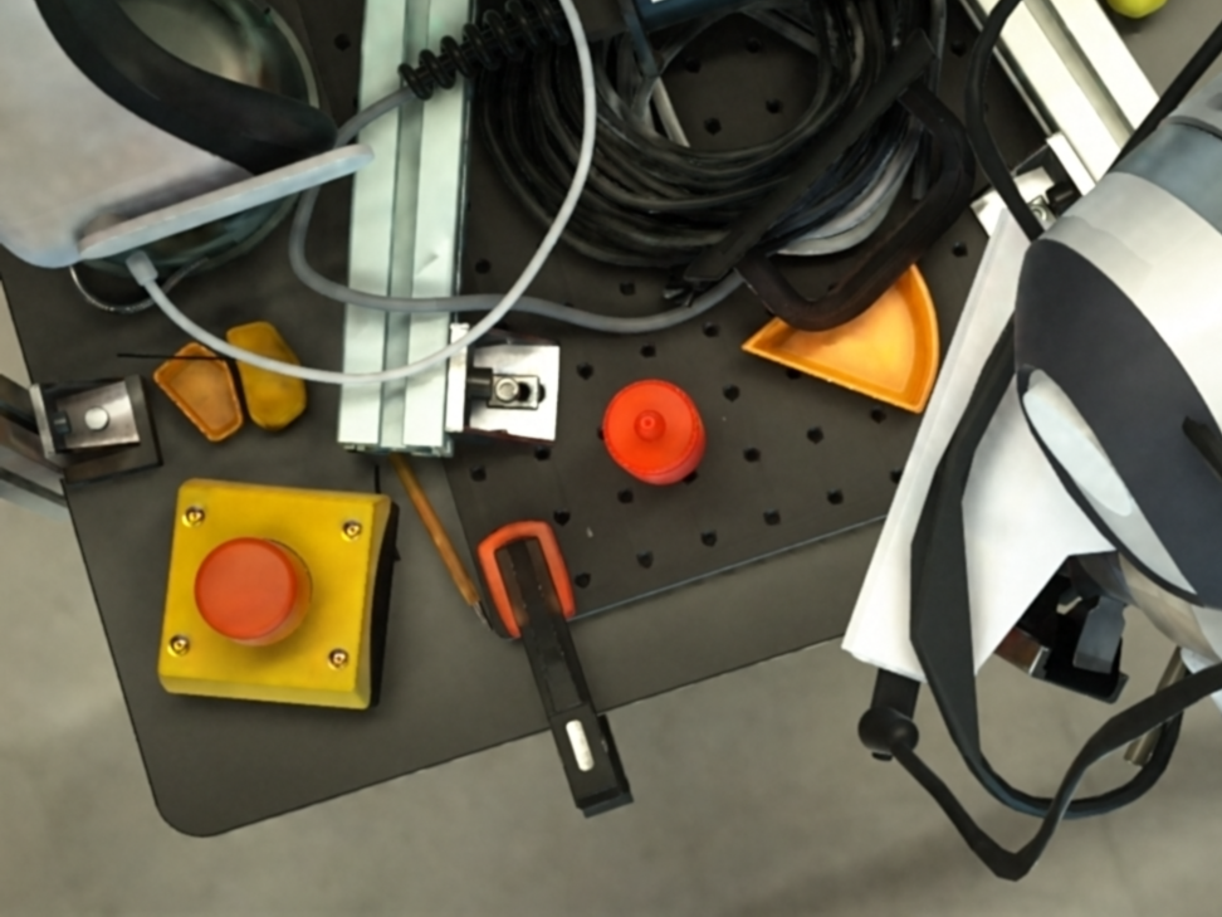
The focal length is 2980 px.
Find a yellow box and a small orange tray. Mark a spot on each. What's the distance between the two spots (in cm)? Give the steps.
Yellow box: pixel (312, 633), depth ~ 108.1 cm
Small orange tray: pixel (190, 386), depth ~ 114.7 cm
Difference in the image plane ~ 10.5 cm
Depth difference = 114.7 - 108.1 = 6.6 cm
Distance = sqrt(difference in the image plane**2 + depth difference**2) = sqrt(10.5**2 + 6.6**2) = 12.4 cm
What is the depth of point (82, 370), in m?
1.150
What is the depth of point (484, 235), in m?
1.150
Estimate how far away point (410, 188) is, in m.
1.124
